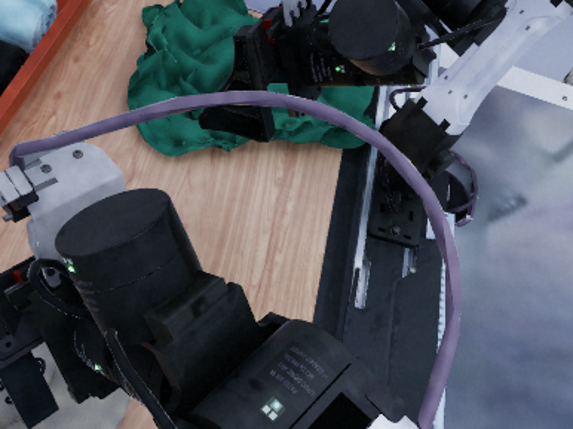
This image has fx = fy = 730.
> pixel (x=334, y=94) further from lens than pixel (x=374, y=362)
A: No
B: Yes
B
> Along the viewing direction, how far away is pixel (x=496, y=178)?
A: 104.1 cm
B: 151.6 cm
A
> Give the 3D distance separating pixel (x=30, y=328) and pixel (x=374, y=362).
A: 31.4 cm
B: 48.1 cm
B
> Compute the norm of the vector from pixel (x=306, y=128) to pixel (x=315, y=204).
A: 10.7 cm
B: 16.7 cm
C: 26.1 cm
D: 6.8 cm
A
